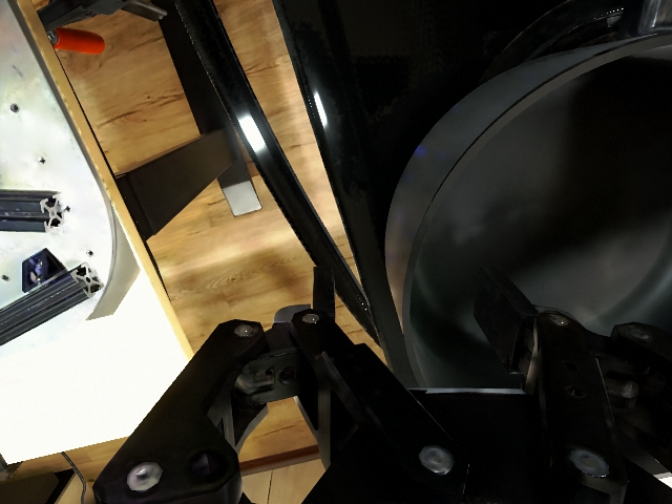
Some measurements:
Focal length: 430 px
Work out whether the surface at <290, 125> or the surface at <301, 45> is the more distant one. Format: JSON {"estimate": "surface at <290, 125>"}
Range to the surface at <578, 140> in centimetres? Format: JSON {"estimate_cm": 22.9}
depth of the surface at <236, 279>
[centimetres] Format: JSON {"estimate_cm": 125.6}
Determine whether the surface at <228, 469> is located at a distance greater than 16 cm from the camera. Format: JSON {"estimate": false}
